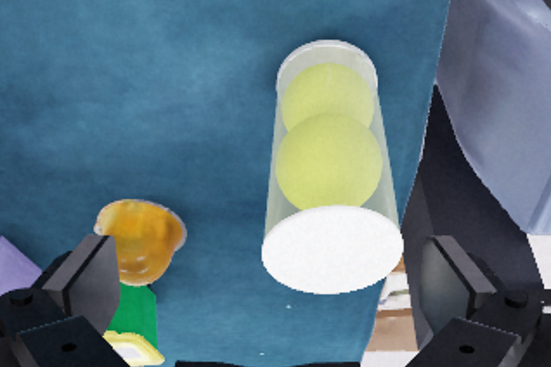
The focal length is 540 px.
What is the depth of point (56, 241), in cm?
54.1
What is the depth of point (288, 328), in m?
0.66
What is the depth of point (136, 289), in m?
0.58
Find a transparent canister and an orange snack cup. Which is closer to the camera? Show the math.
Transparent canister: at (338, 92), depth ≈ 32.2 cm
Orange snack cup: at (158, 229), depth ≈ 49.0 cm
Comparison: 32.2 < 49.0
Closer: transparent canister
